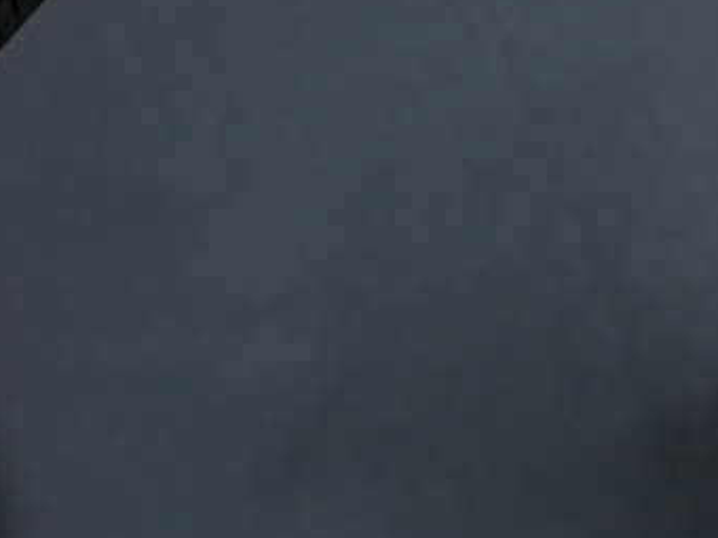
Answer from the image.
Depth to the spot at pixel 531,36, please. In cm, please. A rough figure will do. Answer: 30
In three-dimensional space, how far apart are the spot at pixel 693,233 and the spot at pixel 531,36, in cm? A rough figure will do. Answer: 6
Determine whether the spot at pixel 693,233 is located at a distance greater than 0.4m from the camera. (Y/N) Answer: N
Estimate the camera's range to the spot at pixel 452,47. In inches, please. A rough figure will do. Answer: 12
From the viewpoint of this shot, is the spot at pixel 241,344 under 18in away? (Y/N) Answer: Y
